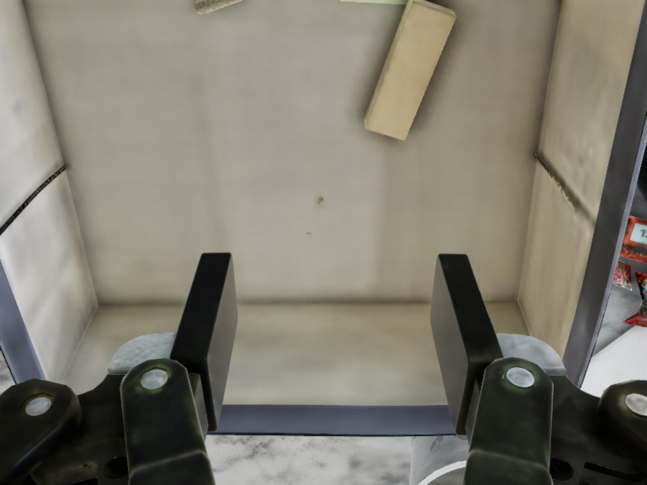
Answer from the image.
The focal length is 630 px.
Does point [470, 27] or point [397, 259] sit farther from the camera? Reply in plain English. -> Farther: point [397, 259]
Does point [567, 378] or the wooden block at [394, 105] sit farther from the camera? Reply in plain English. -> Farther: the wooden block at [394, 105]
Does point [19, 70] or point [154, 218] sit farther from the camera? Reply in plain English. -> Farther: point [154, 218]
